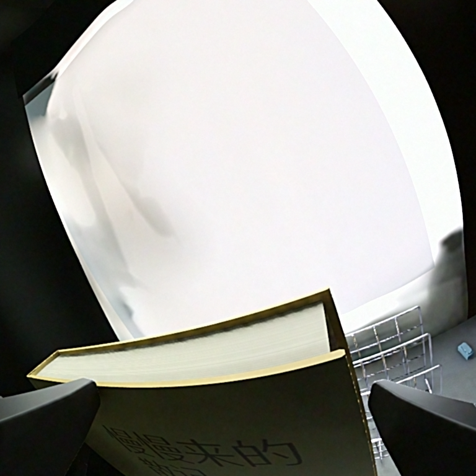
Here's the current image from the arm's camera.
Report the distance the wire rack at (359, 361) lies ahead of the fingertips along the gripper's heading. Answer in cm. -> 17.9 cm
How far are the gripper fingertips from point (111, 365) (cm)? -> 5.1 cm
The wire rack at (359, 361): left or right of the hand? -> right
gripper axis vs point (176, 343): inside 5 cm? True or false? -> true
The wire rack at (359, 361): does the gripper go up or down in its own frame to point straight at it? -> down
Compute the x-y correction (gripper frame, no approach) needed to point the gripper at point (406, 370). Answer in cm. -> right: 27.9 cm and down: 16.5 cm
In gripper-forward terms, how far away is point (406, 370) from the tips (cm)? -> 23.4 cm
